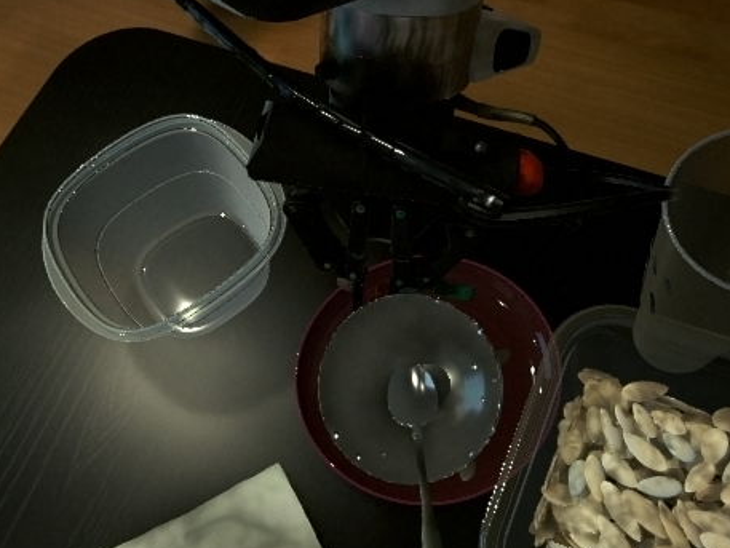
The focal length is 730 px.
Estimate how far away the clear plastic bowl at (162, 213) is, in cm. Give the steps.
Actual size ≈ 15.6 cm
Edge pixels: (105, 148), (225, 320)
Apparent size = √((225 − 105)² + (320 − 148)²) = 210 px
Distance = focal length × actual size ÷ apparent size = 730 × 15.6 ÷ 210 = 54.2 cm
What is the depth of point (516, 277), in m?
0.554
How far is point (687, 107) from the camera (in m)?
1.396
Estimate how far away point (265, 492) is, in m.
0.517
